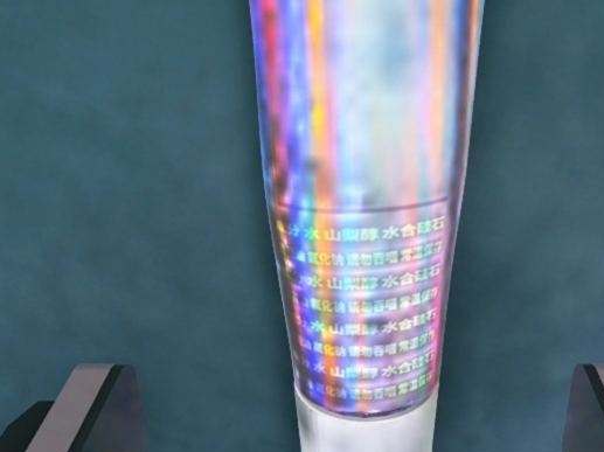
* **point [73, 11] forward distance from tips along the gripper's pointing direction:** 71 mm
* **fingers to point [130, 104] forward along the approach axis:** 71 mm
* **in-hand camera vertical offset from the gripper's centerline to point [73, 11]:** Up by 45 mm
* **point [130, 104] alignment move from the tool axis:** Left by 50 mm; up by 26 mm
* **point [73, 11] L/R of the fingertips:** Left
